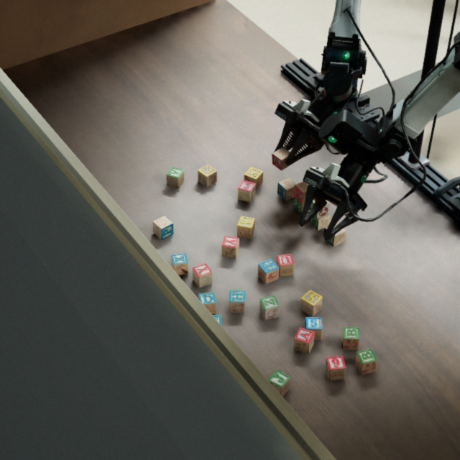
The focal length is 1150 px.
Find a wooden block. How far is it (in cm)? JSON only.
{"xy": [205, 173], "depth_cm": 240.8}
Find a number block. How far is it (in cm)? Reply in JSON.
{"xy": [337, 370], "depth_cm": 201.5}
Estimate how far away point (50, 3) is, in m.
2.688
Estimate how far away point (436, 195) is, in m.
2.367
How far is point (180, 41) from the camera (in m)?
2.830
